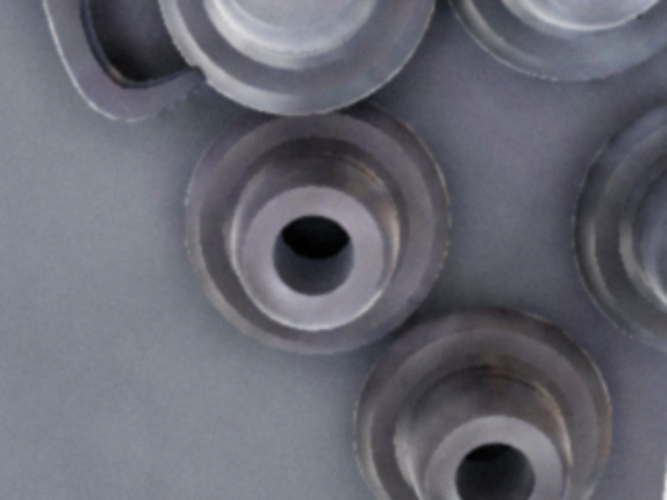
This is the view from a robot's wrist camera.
> Is point column 11, row 247 within 2.1 cm of the gripper's line of approach?
1: No
2: Yes
1: No
> distance gripper fingertips→the single rubber stopper near column 233, row 212?
1: 11.3 cm
2: 22.4 cm
1: 11.3 cm
> How far ahead along the tool axis is point column 11, row 247 from the TCP?
1: 2.7 cm
2: 11.7 cm
3: 5.6 cm
2: 11.7 cm
